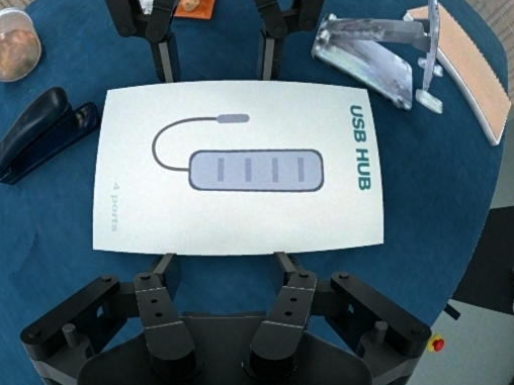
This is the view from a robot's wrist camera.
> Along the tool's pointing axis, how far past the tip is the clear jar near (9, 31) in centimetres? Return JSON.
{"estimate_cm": 1.0}
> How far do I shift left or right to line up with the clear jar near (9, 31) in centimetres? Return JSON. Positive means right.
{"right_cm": -21.6}
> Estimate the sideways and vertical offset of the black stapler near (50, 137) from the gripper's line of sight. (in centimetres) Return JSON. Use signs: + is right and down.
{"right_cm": -15.7, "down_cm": -8.9}
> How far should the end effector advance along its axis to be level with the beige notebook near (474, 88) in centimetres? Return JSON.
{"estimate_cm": 4.7}
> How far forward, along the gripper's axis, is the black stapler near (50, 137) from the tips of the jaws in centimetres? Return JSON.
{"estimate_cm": 3.7}
